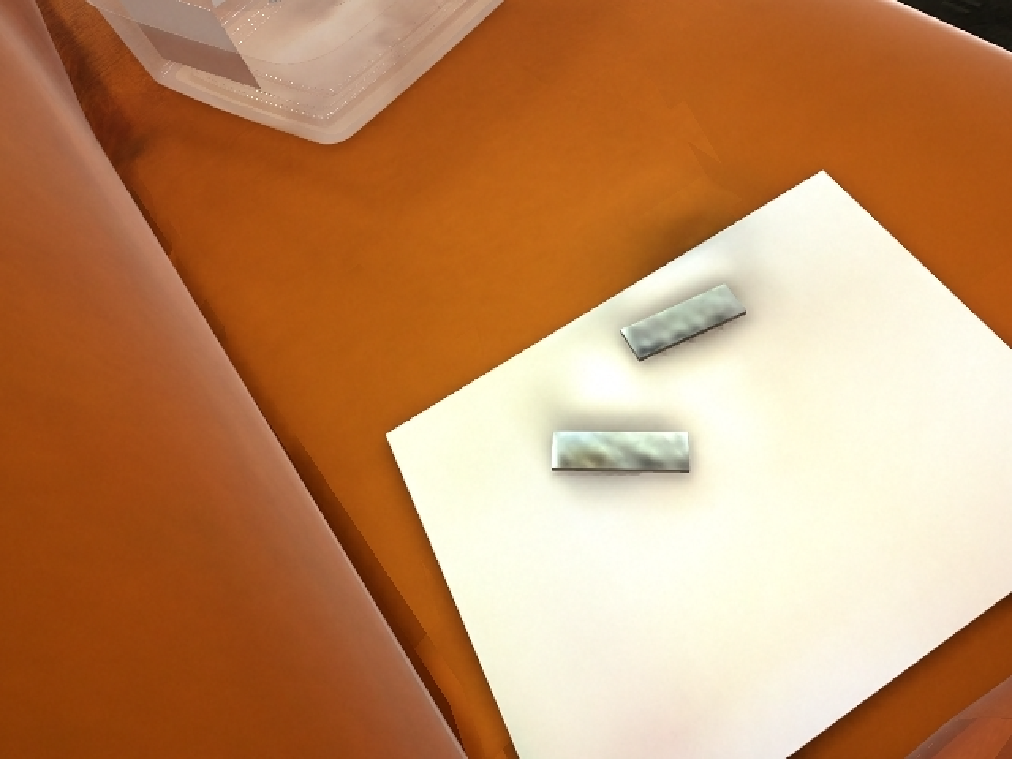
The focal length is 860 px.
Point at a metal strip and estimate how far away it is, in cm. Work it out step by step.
Position in the image: (641, 456)
Opposite edges: (552, 452), (689, 452)
Apparent size = 689 - 552 = 137 px
Actual size ~ 6.2 cm
Depth = focal length * actual size / apparent size = 860 * 6.2 / 137 = 38.9 cm
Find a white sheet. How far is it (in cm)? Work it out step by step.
Position in the image: (862, 445)
Opposite edges: (479, 661), (1004, 343)
Apparent size = sqrt((1004 - 479)**2 + (661 - 343)**2) = 614 px
Actual size ~ 27.6 cm
Depth = focal length * actual size / apparent size = 860 * 27.6 / 614 = 38.7 cm
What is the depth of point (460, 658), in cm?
37.3
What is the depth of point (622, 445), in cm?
39.8
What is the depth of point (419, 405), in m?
0.444
